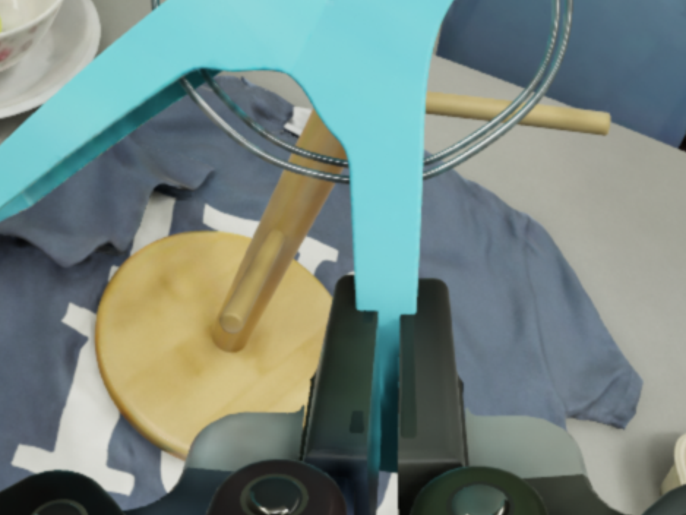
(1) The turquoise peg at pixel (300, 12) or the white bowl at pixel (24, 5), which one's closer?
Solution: turquoise peg
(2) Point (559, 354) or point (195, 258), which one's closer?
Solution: point (195, 258)
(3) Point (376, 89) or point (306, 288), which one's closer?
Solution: point (376, 89)
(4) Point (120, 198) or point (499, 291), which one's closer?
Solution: point (120, 198)
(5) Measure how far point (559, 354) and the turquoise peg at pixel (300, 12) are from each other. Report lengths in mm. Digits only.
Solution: 480
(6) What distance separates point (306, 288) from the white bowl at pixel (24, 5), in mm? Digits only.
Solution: 328
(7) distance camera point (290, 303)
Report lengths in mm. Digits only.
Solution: 435
